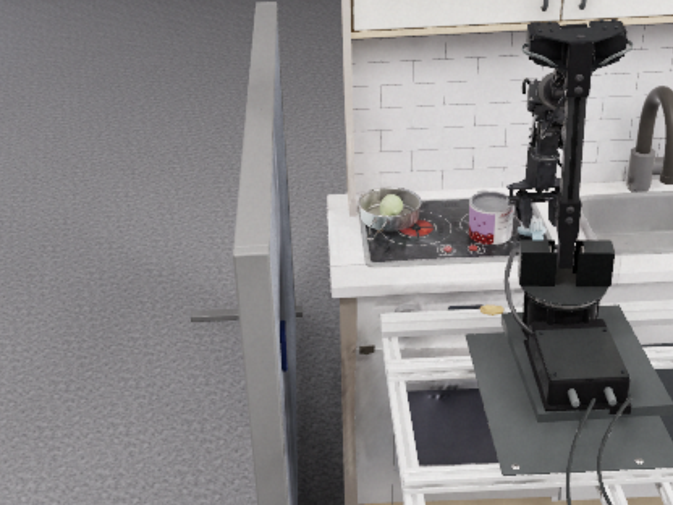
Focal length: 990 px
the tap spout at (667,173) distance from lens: 5ft
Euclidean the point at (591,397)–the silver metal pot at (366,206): 2ft
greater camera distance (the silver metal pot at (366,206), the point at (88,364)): the point at (88,364)
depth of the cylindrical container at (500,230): 5ft
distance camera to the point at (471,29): 5ft
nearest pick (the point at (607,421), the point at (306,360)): the point at (607,421)
